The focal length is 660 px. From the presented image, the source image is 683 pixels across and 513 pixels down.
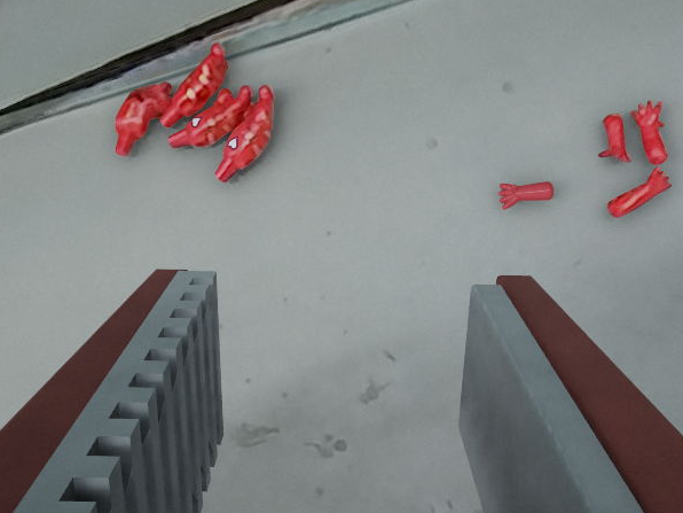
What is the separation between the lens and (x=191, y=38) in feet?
0.979

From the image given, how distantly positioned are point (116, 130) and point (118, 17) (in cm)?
5.1

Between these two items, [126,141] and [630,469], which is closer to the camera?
[630,469]

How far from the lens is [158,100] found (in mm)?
296

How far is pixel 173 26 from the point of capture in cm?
28.5

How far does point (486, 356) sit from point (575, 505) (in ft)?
0.080

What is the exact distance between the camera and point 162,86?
30.0cm

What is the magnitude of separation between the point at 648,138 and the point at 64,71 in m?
0.246

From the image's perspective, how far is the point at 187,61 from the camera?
30.7 cm

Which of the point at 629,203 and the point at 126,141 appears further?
the point at 126,141

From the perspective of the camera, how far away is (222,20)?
0.292 m

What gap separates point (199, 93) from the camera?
29.2 cm

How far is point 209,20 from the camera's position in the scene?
0.921ft

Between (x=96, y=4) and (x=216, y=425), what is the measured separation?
0.964ft

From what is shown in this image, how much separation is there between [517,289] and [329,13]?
0.254m

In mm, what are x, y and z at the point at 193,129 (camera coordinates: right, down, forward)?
(-64, -55, 286)

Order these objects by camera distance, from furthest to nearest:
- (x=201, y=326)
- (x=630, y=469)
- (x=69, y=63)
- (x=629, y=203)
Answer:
(x=69, y=63) → (x=629, y=203) → (x=201, y=326) → (x=630, y=469)

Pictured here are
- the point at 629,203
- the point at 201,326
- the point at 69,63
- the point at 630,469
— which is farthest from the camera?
the point at 69,63

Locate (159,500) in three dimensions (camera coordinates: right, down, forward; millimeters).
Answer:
(-13, 18, 48)

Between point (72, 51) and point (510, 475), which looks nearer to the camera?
point (510, 475)

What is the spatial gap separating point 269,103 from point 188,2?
0.191ft

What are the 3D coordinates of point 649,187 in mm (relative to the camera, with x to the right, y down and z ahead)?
(114, -25, 245)

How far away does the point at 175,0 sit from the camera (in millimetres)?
293
